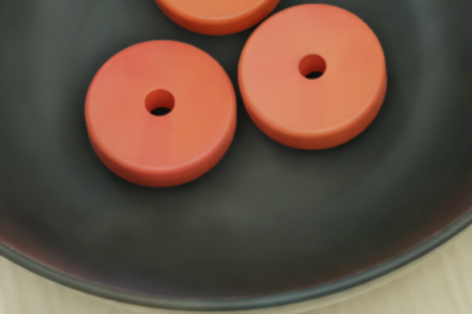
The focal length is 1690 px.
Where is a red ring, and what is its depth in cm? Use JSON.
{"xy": [195, 81], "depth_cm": 41.7}
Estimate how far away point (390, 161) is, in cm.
42.0
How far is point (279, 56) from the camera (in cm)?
41.9
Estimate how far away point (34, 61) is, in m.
0.429
